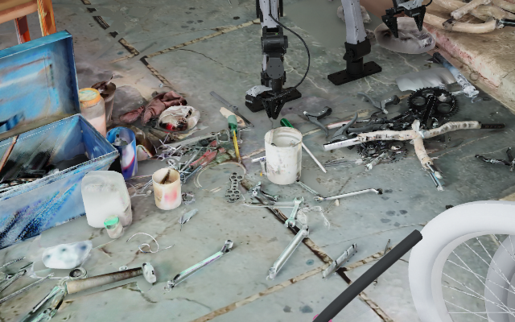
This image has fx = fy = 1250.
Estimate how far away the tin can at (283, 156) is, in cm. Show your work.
Real size ≈ 18.8 cm
Opposite edges: (283, 126), (283, 184)
Apparent size = 184 - 126 = 58 px
Depth = focal length × real size / apparent size = 1250 × 18.8 / 58 = 405.2 cm
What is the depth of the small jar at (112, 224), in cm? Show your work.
Real size ≈ 7.3 cm
Opposite edges: (109, 215), (118, 237)
Apparent size = √((118 - 109)² + (237 - 215)²) = 24 px
Depth = focal length × real size / apparent size = 1250 × 7.3 / 24 = 380.2 cm
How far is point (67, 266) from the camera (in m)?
3.73
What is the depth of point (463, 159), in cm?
412.0
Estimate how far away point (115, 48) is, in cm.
485.0
